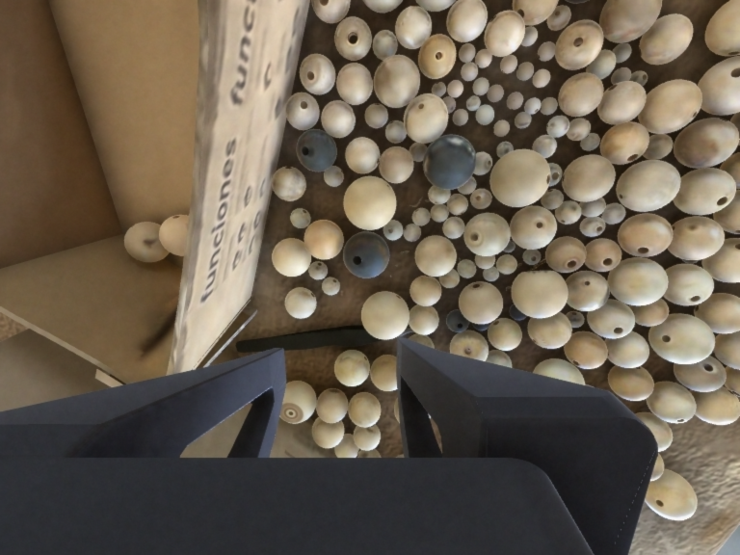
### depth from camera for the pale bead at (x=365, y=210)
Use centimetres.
~18.8 centimetres.

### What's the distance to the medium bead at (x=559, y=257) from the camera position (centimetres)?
~19.7 centimetres.

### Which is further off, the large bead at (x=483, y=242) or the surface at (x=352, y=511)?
The large bead at (x=483, y=242).

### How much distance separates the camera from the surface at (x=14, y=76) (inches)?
~6.5 inches.

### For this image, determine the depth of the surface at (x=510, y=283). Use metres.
~0.224 metres.

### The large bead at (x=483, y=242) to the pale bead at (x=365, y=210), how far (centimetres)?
~6.7 centimetres.

